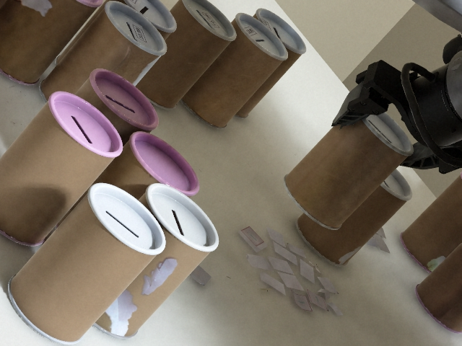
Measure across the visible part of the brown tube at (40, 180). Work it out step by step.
Physical size ≈ 7.0 cm
Edges: (5, 151), (72, 207)
Size in pixels = √((72 - 5)² + (207 - 151)²) = 87 px
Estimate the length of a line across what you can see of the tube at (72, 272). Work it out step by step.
Physical size ≈ 6.9 cm
Edges: (42, 245), (110, 305)
Size in pixels = √((110 - 42)² + (305 - 245)²) = 91 px
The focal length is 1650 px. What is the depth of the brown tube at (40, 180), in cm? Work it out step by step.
Distance from the camera = focal length × physical size / size in pixels = 1650 × 7.0 / 87 = 132.8 cm
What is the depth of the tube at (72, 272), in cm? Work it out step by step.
Distance from the camera = focal length × physical size / size in pixels = 1650 × 6.9 / 91 = 125.1 cm
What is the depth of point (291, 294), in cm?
160.9
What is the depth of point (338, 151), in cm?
152.7
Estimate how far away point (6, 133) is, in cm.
145.9
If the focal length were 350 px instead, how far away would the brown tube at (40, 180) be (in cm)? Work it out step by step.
Distance from the camera = focal length × physical size / size in pixels = 350 × 7.0 / 87 = 28.2 cm
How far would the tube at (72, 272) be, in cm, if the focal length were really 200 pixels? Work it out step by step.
Distance from the camera = focal length × physical size / size in pixels = 200 × 6.9 / 91 = 15.2 cm
